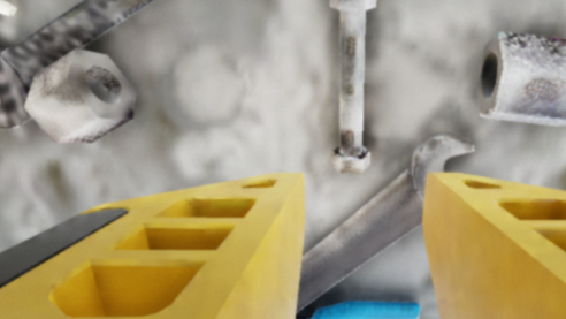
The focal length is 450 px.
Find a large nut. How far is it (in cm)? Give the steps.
Pixel: (526, 68)
Endpoints: (531, 123), (540, 35)
Span in the image = sqrt((540 - 531)^2 + (123 - 35)^2) = 88 px
Physical span: about 2.1 cm
Depth = focal length * physical span / span in the image = 450 * 2.1 / 88 = 10.7 cm
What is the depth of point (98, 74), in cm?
12.1
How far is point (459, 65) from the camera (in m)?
0.12
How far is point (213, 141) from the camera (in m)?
0.13
